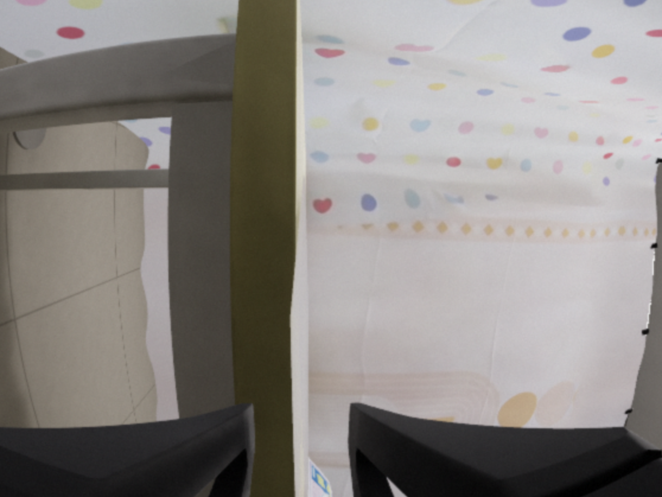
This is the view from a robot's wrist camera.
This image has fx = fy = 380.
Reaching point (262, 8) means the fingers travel 1.6 cm left, 14.2 cm up and 4.6 cm forward.
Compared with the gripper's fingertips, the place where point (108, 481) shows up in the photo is lower.
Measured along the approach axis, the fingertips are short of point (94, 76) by 7.9 cm.
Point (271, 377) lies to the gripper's left.
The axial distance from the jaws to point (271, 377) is 4.6 cm.
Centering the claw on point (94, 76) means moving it 11.2 cm left and 13.2 cm up.
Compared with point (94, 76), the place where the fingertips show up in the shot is lower.
